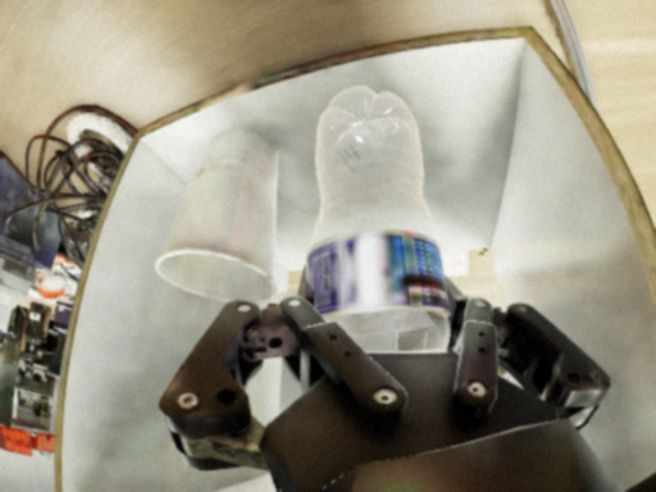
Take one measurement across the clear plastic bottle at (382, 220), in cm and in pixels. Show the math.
Physical size ≈ 5.5 cm
Endpoints: (314, 231), (430, 213)
Size in the image = sqrt((430 - 314)^2 + (231 - 213)^2) = 117 px
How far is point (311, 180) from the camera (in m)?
0.280
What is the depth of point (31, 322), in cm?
98.8
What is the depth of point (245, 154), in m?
0.213
